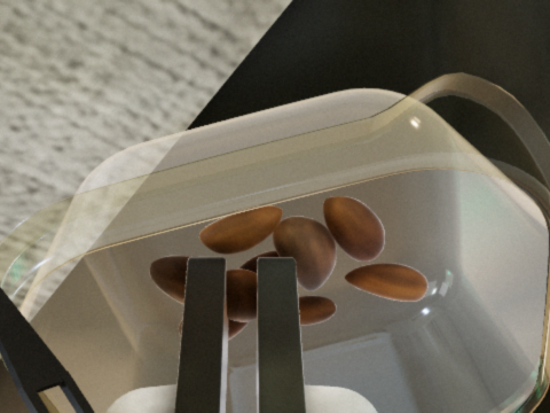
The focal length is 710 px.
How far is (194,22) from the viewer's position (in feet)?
0.37

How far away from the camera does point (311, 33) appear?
0.12 m

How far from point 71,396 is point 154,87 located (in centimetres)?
7.0

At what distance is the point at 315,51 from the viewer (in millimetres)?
122

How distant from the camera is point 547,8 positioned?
121mm

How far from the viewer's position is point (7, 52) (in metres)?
0.11

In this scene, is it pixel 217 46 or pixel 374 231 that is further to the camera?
pixel 374 231

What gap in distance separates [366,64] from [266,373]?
5.5 centimetres

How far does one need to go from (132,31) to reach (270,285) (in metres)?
0.05

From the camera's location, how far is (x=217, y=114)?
12.8cm

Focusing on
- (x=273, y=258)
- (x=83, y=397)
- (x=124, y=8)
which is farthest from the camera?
(x=273, y=258)

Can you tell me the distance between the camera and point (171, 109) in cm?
12.4

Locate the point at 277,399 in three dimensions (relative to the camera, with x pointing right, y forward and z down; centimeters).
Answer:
(0.0, 11.1, 3.0)

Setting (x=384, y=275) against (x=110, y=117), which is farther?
(x=384, y=275)

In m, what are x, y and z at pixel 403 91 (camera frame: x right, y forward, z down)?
(0.023, 0.129, -0.021)

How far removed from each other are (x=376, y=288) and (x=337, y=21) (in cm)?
6.0

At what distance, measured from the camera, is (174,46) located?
0.12 m
